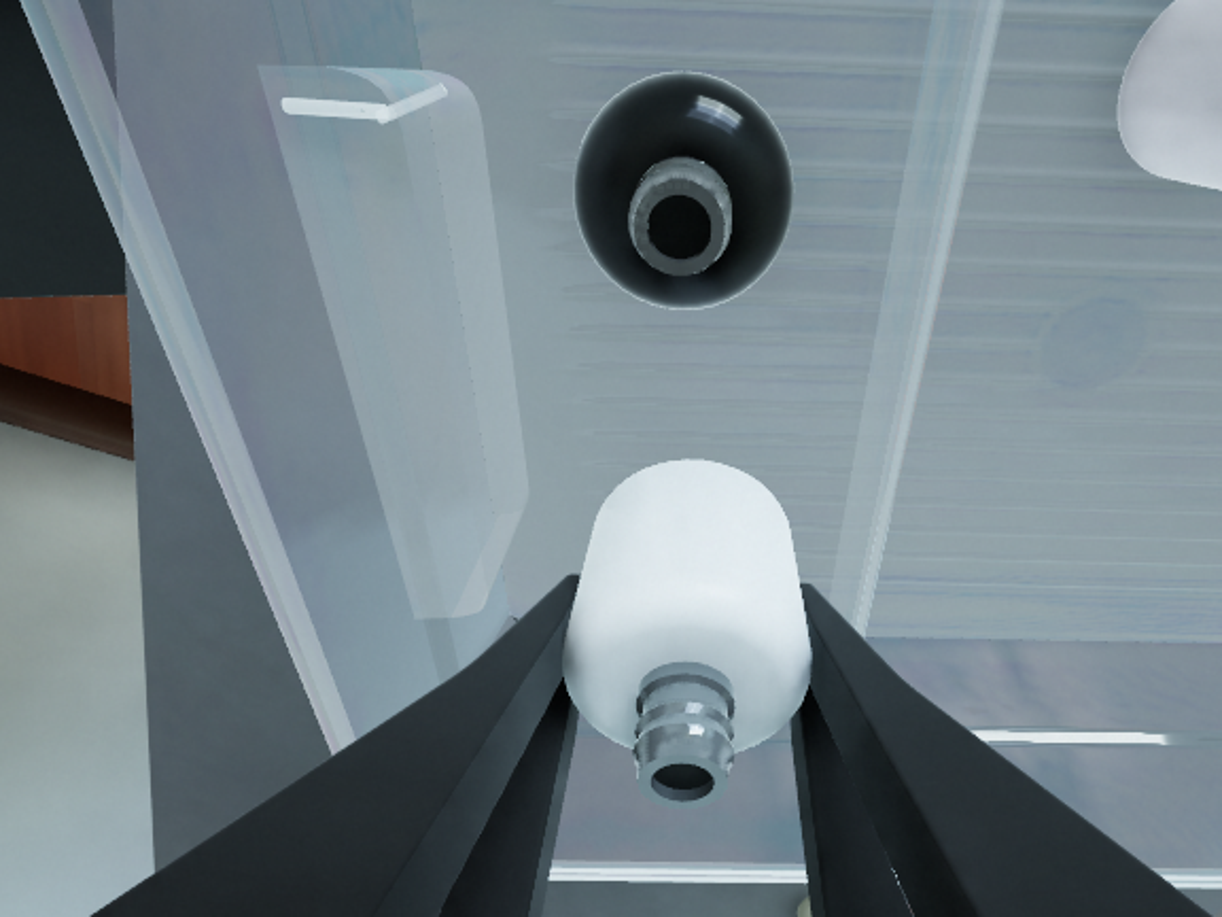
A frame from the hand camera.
1. Verify: width of the white bottle @ (650, 642) > 0.02 m? (yes/no)
Yes.
2. length the white bottle @ (650, 642) please
I need it in meters.
0.049 m.
3. Can you tell whether the black bottle @ (652, 223) is broader than 0.02 m? (yes/no)
Yes.
4. What is the true 3D distance from the white bottle @ (650, 642) to the black bottle @ (652, 223)? I need it in meters.
0.051 m.
5. Work out how far the black bottle @ (652, 223) is from the camera's viewpoint. I need it in meters.
0.076 m.
